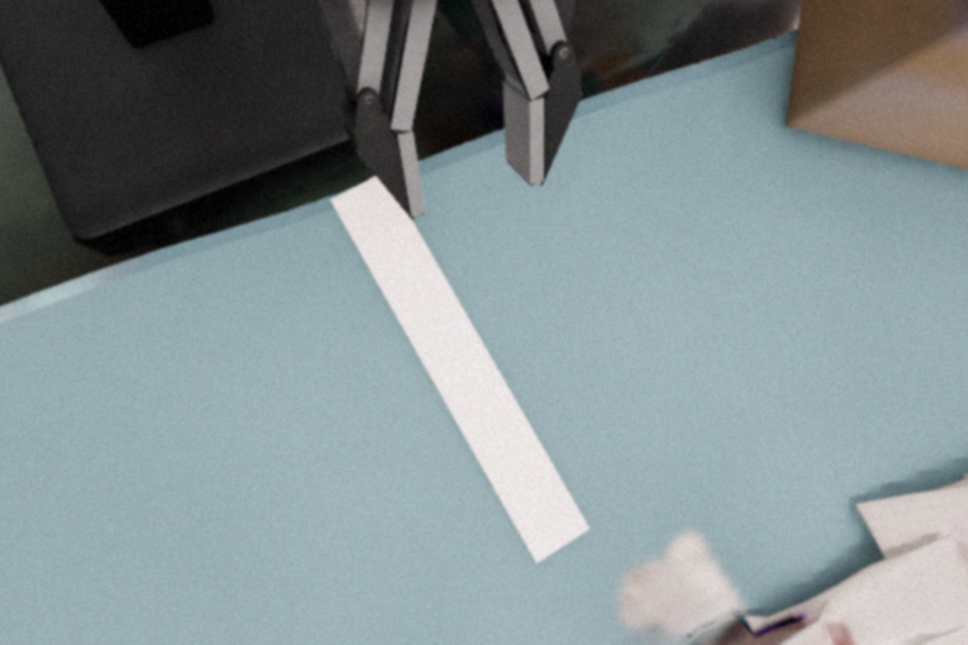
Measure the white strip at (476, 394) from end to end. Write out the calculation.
Real span ≈ 23.0 cm
Opposite edges: (357, 185), (562, 545)
Span in pixels = √((562 − 357)² + (545 − 185)²) = 414 px
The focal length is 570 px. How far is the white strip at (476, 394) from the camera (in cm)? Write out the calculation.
Distance = focal length × real span ÷ span in pixels = 570 × 23.0 ÷ 414 = 31.7 cm
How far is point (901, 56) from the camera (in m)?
0.278
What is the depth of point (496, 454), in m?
0.315
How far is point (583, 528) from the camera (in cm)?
31.5
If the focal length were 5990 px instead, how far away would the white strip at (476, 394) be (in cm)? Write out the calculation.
Distance = focal length × real span ÷ span in pixels = 5990 × 23.0 ÷ 414 = 332.8 cm
